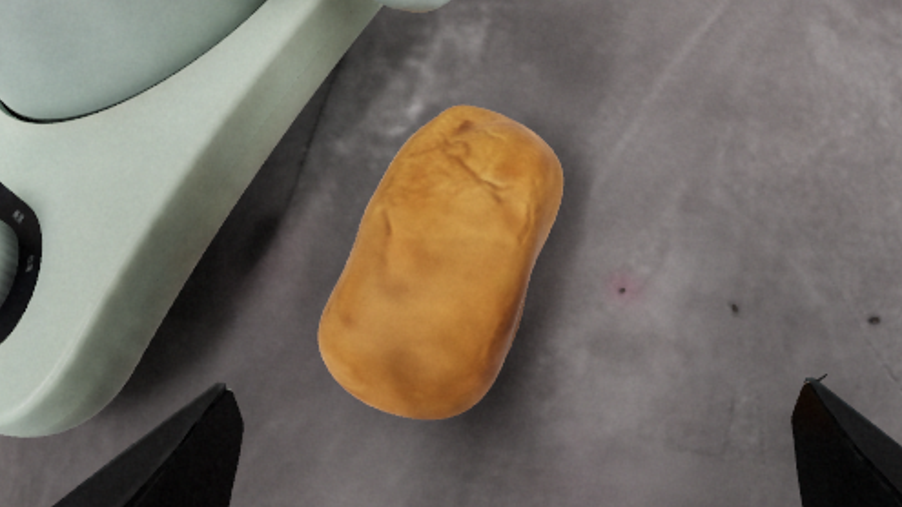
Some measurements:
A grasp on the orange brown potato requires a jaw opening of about 44 millimetres.
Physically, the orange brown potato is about 85 millimetres in length.
